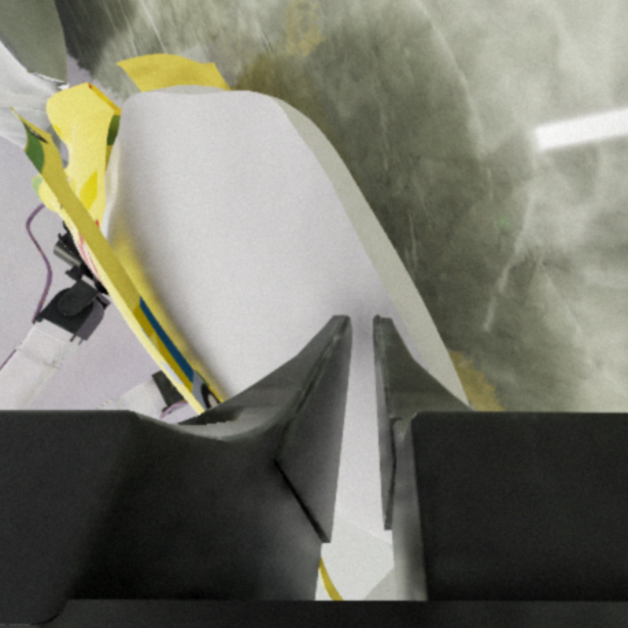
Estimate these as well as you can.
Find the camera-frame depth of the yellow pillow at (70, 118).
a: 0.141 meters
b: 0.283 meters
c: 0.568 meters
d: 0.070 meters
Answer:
b
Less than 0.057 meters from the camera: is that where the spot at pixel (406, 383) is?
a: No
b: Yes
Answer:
a
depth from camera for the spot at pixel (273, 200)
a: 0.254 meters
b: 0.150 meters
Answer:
b
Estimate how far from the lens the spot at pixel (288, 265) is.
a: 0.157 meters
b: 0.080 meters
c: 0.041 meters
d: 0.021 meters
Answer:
a
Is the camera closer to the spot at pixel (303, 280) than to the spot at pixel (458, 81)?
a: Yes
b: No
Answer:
b
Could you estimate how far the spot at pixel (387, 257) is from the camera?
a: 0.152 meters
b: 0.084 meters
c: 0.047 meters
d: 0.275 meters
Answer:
a
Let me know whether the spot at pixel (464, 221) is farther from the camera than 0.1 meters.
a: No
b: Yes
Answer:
b
